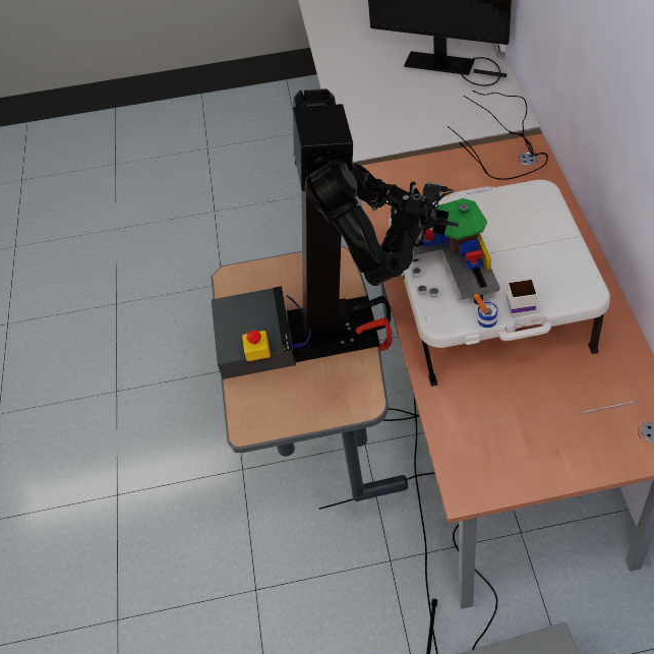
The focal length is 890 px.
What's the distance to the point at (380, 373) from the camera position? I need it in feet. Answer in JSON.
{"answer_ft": 8.2}
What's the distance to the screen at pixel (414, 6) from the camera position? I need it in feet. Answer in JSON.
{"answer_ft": 10.7}
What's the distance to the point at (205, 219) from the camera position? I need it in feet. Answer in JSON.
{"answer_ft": 13.4}
